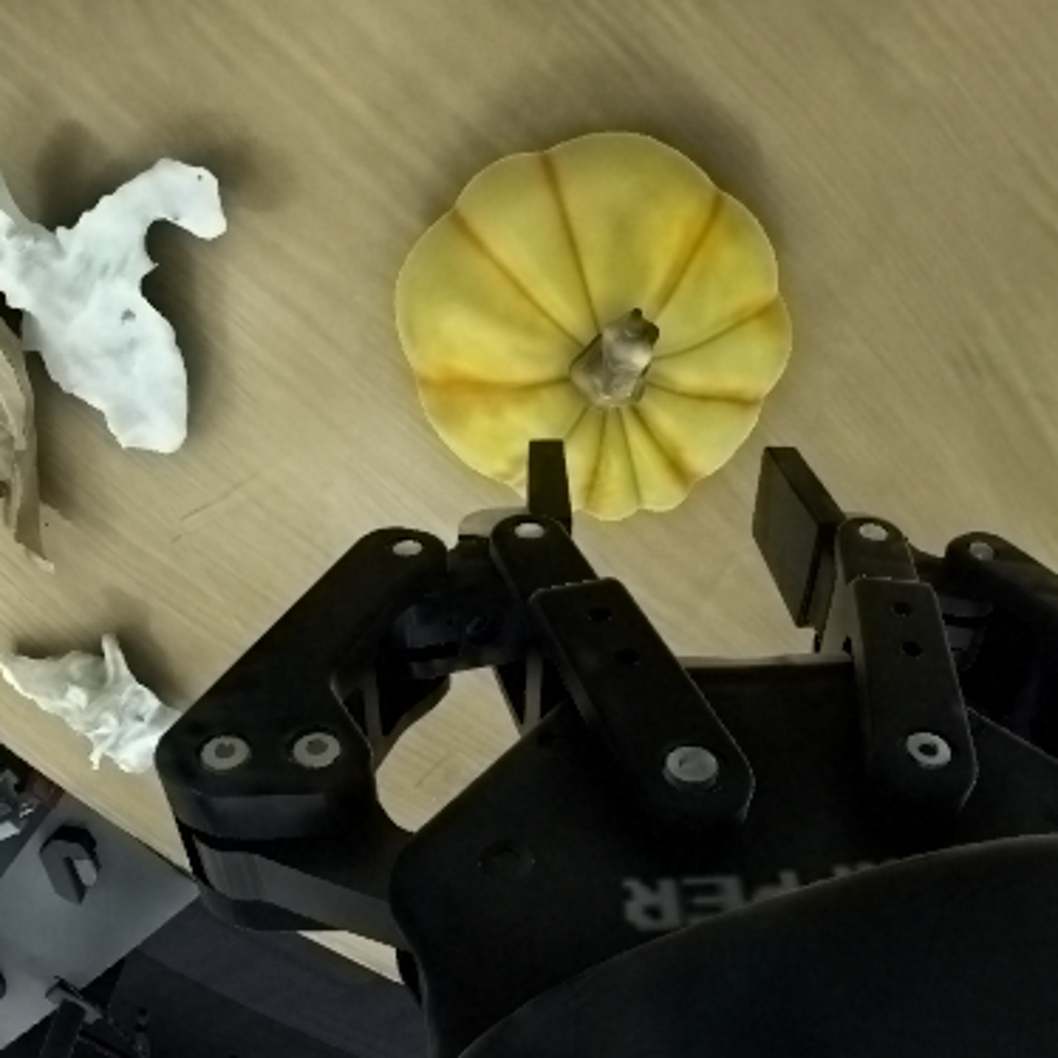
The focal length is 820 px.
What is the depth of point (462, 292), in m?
0.241
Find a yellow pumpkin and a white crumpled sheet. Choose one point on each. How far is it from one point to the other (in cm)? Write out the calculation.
Yellow pumpkin: at (592, 278), depth ~ 23.5 cm
White crumpled sheet: at (86, 267), depth ~ 27.8 cm
Difference across the image ~ 18.2 cm
Depth difference = 27.8 - 23.5 = 4.3 cm
Total distance = sqrt(difference across the image**2 + depth difference**2) = sqrt(18.2**2 + 4.3**2) = 18.7 cm
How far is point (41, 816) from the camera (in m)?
0.568
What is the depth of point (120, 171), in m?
0.287
